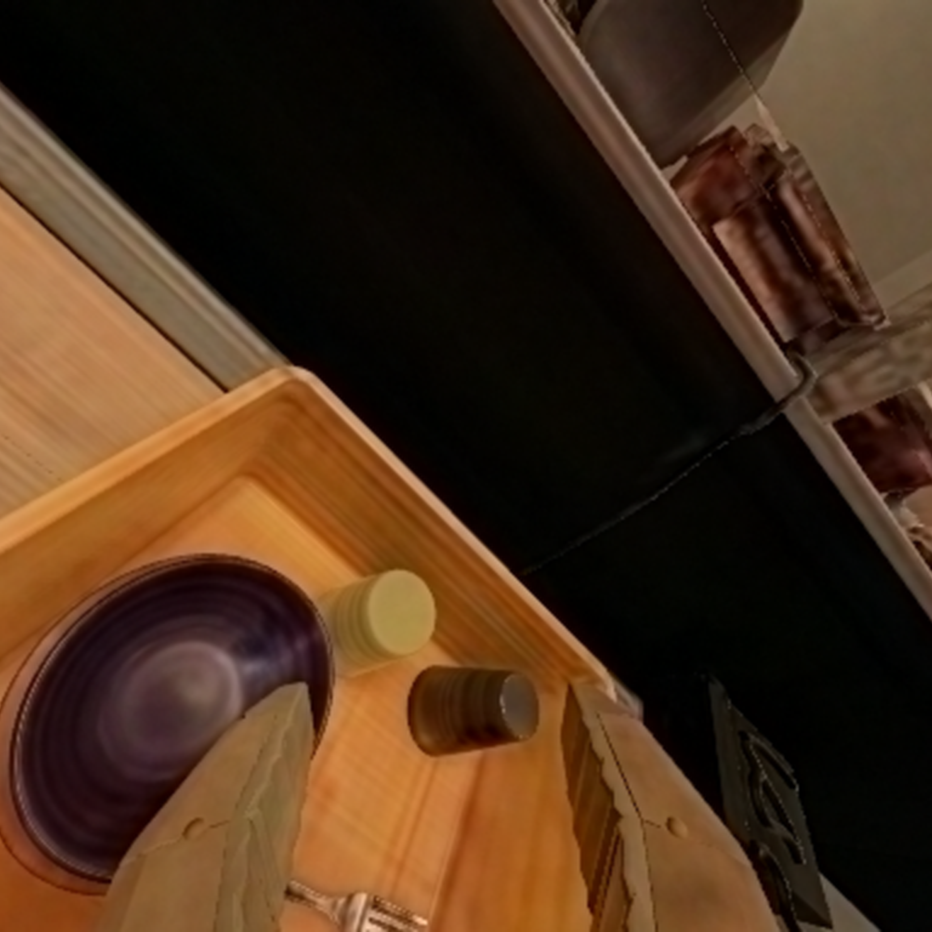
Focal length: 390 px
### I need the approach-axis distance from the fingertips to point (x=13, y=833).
24 mm

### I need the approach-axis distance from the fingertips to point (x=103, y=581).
141 mm

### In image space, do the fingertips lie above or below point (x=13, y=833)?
above

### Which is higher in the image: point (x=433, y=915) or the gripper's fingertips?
the gripper's fingertips

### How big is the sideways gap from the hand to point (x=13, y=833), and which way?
left: 182 mm

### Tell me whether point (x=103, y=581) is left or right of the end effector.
left

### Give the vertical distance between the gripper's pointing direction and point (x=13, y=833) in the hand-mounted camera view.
down: 107 mm

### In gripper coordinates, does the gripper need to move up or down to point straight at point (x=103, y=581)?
down

